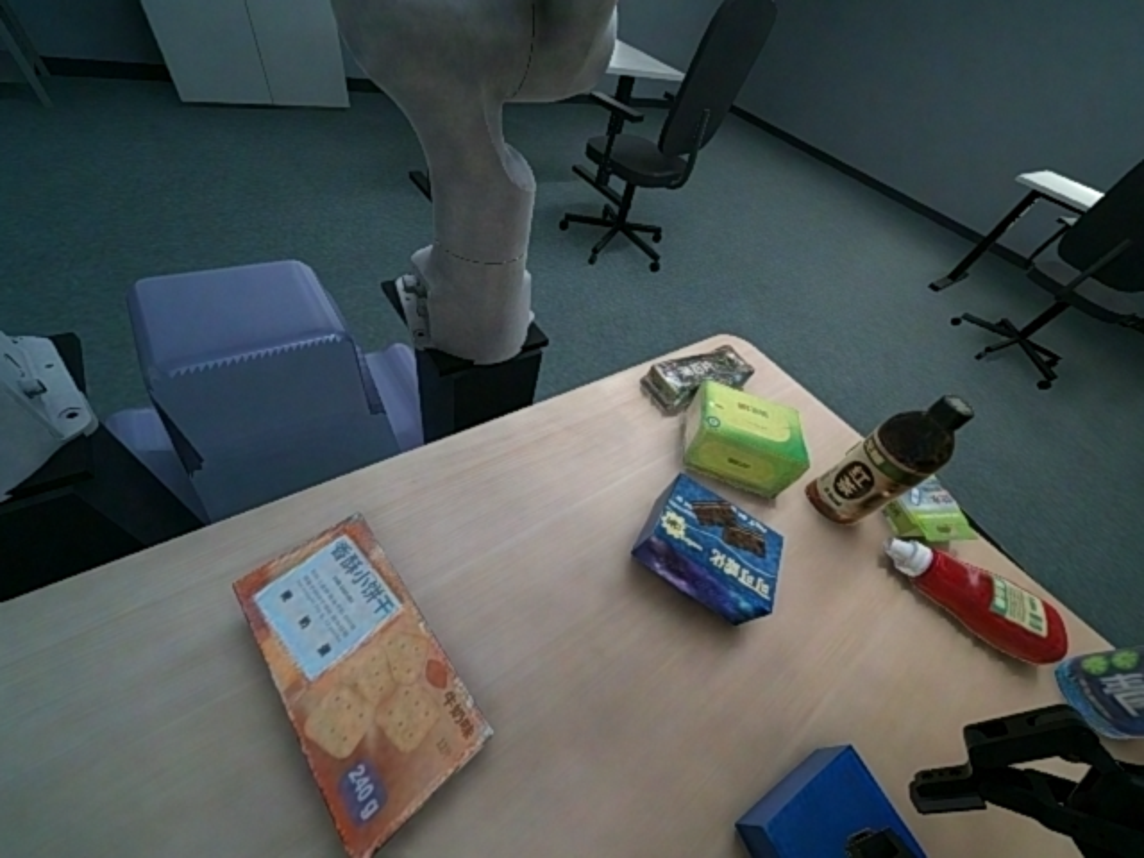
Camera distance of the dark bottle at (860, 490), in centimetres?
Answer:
roughly 48.5 cm
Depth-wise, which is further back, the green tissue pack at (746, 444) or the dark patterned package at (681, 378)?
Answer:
the dark patterned package
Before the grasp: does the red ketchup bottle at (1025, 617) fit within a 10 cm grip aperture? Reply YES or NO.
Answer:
YES
